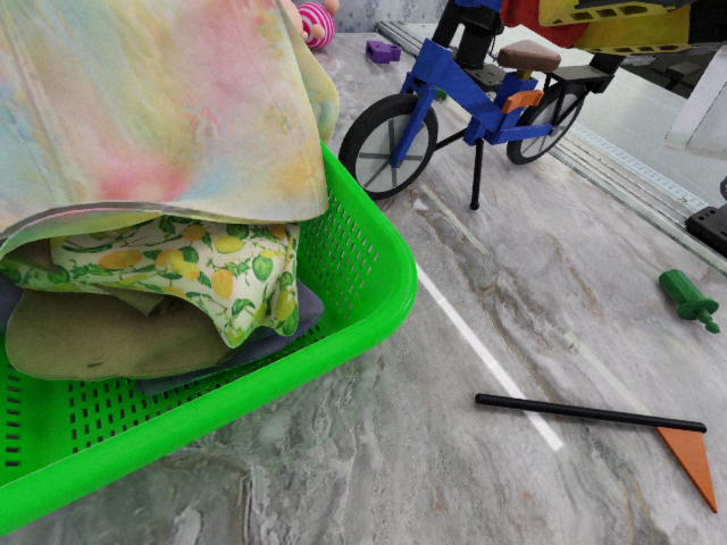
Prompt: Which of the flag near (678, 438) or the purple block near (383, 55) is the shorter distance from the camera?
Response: flag

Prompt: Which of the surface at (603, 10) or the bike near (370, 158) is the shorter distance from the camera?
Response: surface at (603, 10)

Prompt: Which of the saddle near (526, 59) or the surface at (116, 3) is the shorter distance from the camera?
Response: surface at (116, 3)

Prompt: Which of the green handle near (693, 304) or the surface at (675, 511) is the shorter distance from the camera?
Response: surface at (675, 511)

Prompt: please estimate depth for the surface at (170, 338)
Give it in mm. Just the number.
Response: 197

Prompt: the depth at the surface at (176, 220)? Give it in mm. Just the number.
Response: 216

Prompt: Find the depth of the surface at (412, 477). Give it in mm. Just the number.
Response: 214

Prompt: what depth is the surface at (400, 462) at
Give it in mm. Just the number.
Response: 218

